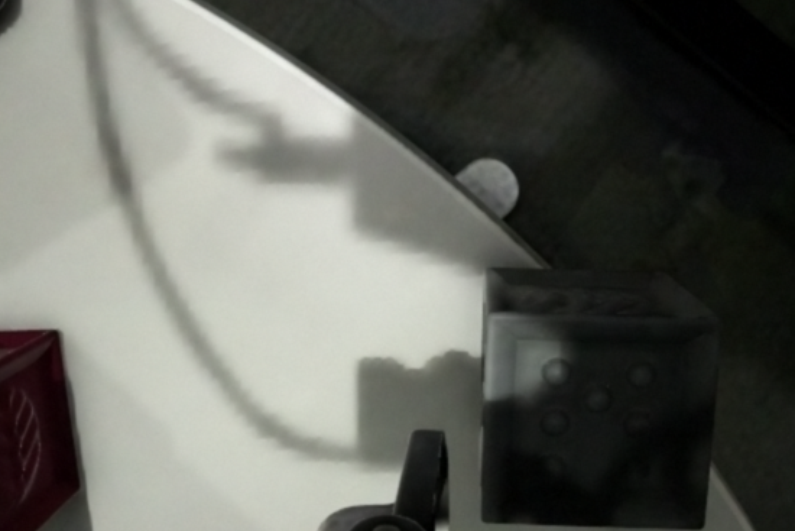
fingertip proximity the point at (401, 255) or the point at (610, 437): The point at (610, 437)
the point at (20, 16) L/R of the fingertips: Left
horizontal and vertical gripper correction for the grey cube at (573, 363): 0.008m to the left, 0.014m up
